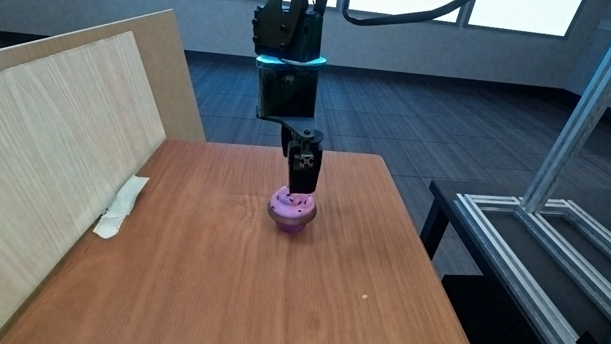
[INFO] the spot at (75,154)-the spot at (394,144) closer to camera: spot at (75,154)
[INFO] farther target (the spot at (406,184), the spot at (451,331)): spot at (406,184)
[INFO] the spot at (308,250) z distance from camera (millimeters): 299
[INFO] distance between the spot at (188,117) and the spot at (406,184) (millimeters): 1383
[INFO] the spot at (188,117) depth value (millimeters): 563
[INFO] distance camera to the spot at (462,258) (millimeters): 1244
[INFO] the spot at (394,144) / the spot at (75,154) distance (millimeters): 2024
